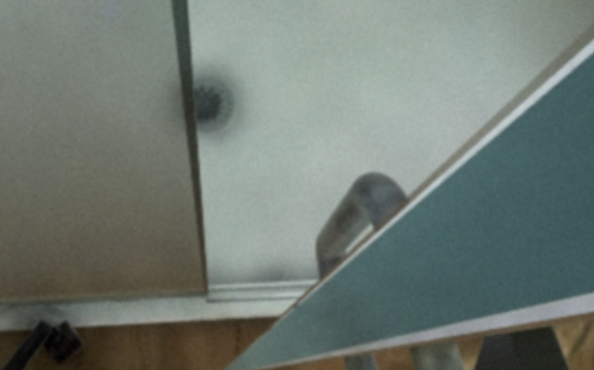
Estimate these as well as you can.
Tell me the distance from the viewpoint to point (253, 185). 1.53 metres
Is point (345, 173) nearer to the camera than the glass shower door at (581, 217), or the other way round? The glass shower door at (581, 217)
Tell me how far into the scene point (277, 186) sits, measured from the camera. 1.53 metres
what is distance of point (449, 108) to the camera 1.59 metres
Point (543, 236) and point (301, 40): which of them is farther from the lens? Point (301, 40)
How far back from the lens is point (490, 86)? 1.61 metres
